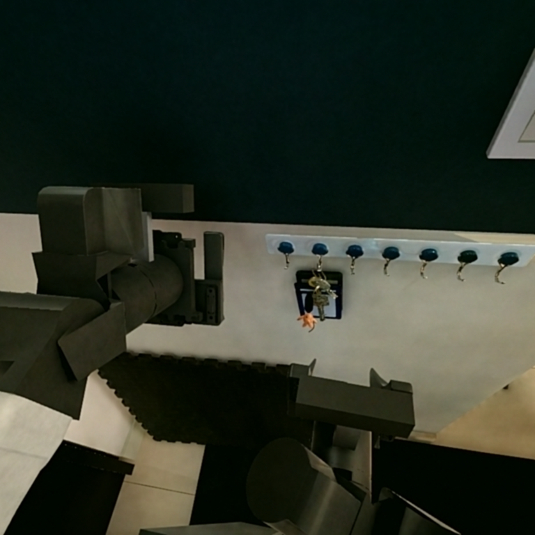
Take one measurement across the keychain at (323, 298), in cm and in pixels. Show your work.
True span ≈ 7.0 cm
Opposite edges: (297, 301), (341, 297)
Span in the image = sqrt((341 - 297)^2 + (301 - 297)^2) = 44 px
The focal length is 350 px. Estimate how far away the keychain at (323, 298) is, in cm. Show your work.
Depth = focal length * true span / span in the image = 350 * 7.0 / 44 = 55.7 cm
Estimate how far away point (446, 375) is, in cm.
73.4
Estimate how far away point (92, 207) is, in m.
0.232
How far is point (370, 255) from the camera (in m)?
0.448
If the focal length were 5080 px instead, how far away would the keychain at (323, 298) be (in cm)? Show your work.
Depth = focal length * true span / span in the image = 5080 * 7.0 / 44 = 808.2 cm
